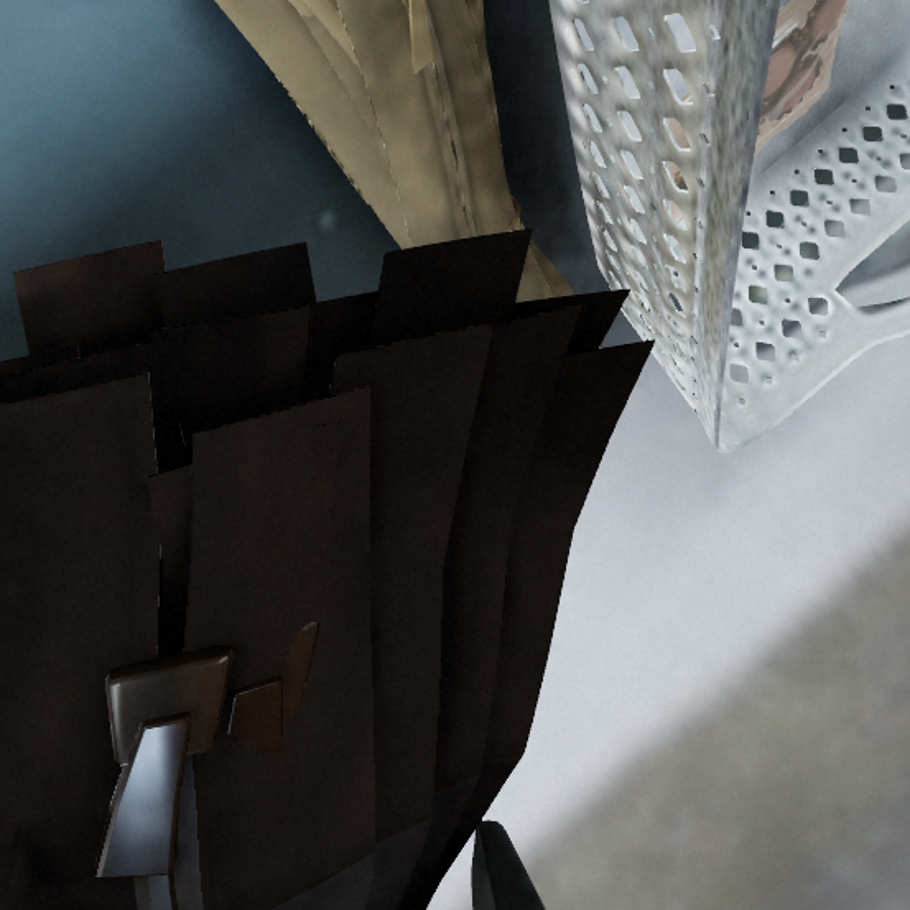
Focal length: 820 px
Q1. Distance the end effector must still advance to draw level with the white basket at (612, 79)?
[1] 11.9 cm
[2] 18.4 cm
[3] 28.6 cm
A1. [1] 11.9 cm

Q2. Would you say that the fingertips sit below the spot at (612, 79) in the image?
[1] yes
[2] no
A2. [1] yes

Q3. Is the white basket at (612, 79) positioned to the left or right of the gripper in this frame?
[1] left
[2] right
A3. [2] right

